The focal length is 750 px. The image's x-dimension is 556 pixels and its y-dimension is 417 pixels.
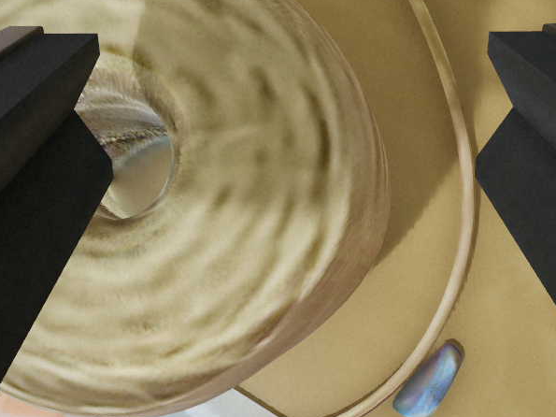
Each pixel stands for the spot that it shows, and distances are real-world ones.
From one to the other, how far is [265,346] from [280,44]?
2.02 inches

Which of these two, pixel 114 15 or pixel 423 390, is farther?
pixel 423 390

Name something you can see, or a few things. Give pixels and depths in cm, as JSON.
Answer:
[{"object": "small tapered scrap", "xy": [421, 397], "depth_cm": 19.3}]

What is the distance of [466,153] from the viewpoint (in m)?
0.195

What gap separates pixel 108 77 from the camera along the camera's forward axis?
13.2 centimetres

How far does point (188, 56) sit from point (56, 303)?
46 mm

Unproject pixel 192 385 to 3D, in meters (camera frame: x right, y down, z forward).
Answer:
(-0.014, 0.029, 0.125)

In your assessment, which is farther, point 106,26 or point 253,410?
point 253,410

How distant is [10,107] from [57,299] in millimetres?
61

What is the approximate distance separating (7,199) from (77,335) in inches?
1.96

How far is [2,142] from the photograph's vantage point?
0.220ft

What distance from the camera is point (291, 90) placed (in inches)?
4.88

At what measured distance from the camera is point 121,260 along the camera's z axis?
12.4cm

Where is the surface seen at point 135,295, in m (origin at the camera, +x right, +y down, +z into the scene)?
(-0.023, 0.014, 0.122)

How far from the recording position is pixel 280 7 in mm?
131

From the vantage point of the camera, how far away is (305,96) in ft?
0.408

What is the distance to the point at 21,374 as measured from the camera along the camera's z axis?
128mm

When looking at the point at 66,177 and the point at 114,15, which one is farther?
the point at 114,15
